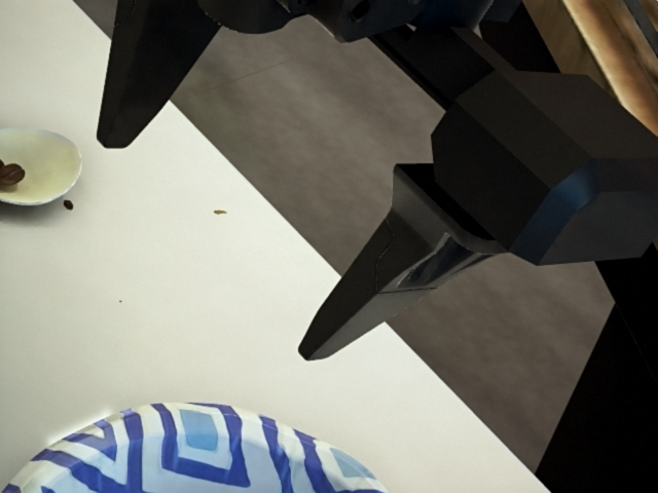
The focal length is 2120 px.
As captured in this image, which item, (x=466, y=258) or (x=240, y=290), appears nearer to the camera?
(x=466, y=258)

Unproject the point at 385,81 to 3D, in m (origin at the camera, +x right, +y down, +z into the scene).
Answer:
(0.059, -0.173, 2.226)

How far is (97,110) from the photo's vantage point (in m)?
0.80

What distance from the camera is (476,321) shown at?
2.01 m

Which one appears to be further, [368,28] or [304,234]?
[304,234]

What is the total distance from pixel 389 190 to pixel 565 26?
3.357 feet

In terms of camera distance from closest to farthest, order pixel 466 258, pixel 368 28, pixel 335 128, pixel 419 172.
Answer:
1. pixel 368 28
2. pixel 419 172
3. pixel 466 258
4. pixel 335 128

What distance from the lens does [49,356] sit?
0.71 meters

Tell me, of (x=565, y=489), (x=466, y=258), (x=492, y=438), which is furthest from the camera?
(x=565, y=489)

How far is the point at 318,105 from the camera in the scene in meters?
2.17

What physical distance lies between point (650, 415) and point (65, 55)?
0.39 meters

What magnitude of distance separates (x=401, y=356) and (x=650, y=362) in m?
0.32

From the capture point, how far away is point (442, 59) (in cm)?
52.5

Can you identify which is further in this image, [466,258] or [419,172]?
[466,258]

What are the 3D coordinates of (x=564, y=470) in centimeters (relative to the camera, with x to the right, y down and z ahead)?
(12.8, 12.2, 115.1)

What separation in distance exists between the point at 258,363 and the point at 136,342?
0.04m

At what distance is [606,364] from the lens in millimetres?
1101

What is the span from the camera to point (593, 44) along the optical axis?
42.10 inches

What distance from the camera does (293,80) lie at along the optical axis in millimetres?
2192

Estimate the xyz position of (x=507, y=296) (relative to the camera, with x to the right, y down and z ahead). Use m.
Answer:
(0.172, 0.048, 2.042)

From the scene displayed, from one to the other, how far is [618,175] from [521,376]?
1.49 metres

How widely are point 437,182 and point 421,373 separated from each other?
0.838 ft

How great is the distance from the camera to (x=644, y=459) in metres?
1.07
